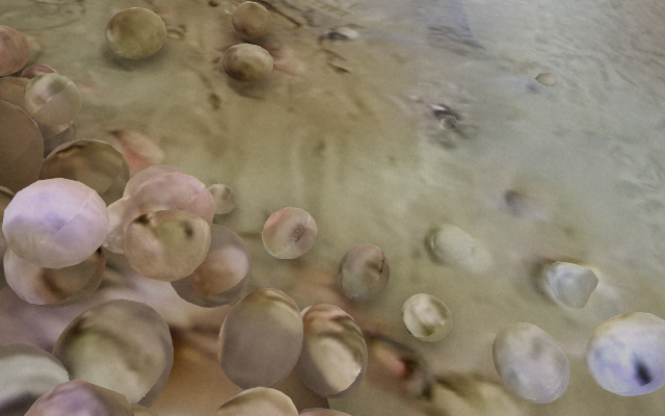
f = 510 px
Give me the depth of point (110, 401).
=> 16.0 cm
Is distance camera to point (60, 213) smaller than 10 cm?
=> nope
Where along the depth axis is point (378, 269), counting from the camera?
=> 36.8 cm
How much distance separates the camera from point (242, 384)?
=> 27.9 cm
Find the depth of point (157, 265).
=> 25.1 cm
